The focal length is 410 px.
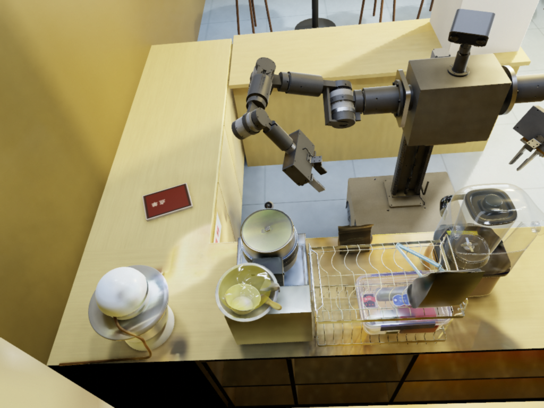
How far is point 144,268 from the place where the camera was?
4.528 feet

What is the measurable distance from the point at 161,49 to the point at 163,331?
192.5cm

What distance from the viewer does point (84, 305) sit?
1.546 metres

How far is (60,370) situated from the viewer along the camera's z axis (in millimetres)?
1460

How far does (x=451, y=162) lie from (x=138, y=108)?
200.4cm

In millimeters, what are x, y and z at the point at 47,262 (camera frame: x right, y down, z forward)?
(-792, 207, 1451)

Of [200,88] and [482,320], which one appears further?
[200,88]

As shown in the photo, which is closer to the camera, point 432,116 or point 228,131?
point 432,116

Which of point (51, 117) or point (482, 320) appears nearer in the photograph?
point (482, 320)

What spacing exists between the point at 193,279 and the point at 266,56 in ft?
4.972

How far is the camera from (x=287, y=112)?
2.528 meters

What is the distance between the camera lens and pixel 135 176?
6.384 ft

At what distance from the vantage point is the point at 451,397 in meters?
1.826

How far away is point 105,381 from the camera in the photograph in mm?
1563

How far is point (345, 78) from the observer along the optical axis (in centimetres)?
230.7

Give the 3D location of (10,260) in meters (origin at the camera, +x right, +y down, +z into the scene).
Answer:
(-0.805, 0.173, 1.272)

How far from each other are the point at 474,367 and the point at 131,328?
1.278 metres
